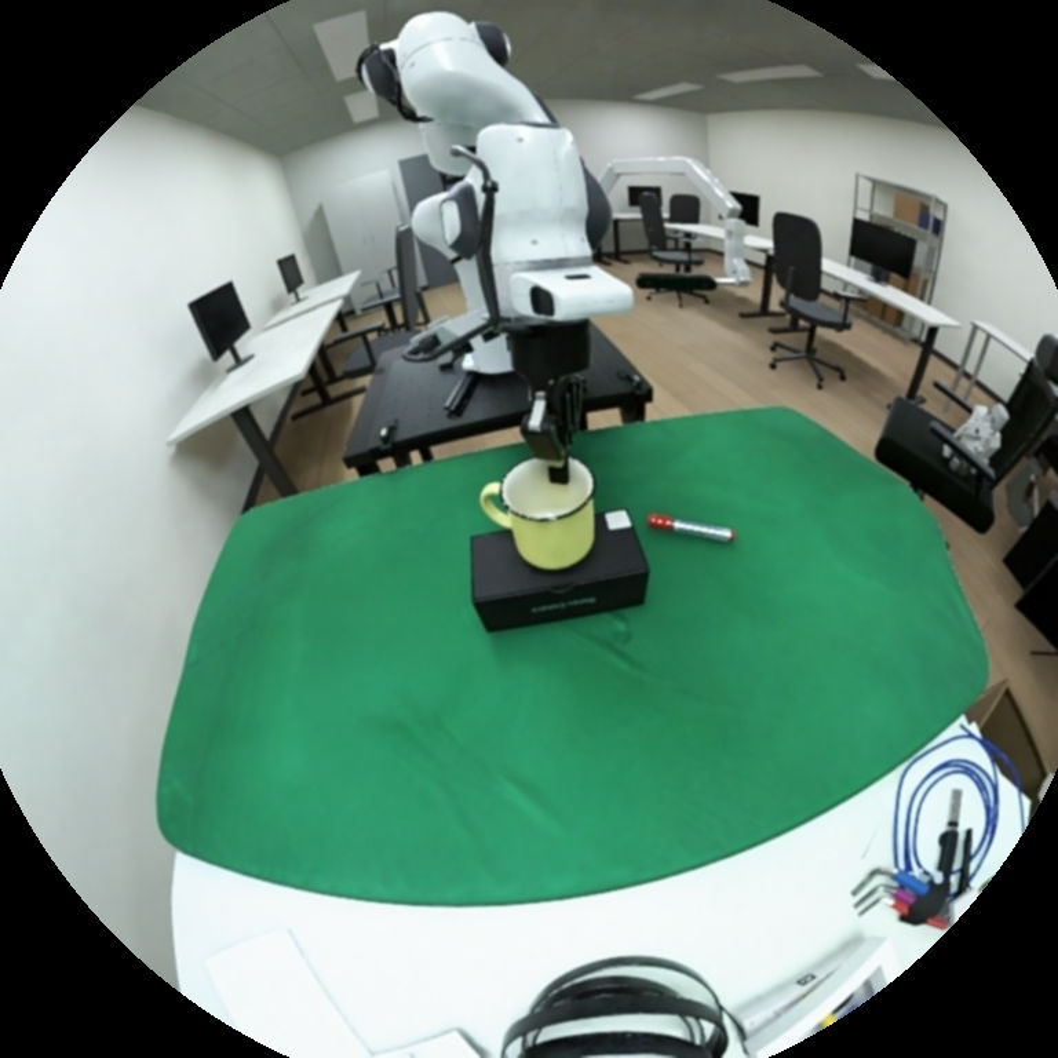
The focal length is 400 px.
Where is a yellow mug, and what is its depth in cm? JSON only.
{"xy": [551, 529], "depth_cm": 37.2}
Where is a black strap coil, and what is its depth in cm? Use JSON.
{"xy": [635, 962], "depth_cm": 20.5}
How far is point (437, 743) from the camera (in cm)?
39.9
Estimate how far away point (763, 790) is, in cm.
30.3
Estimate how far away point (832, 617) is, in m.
0.413
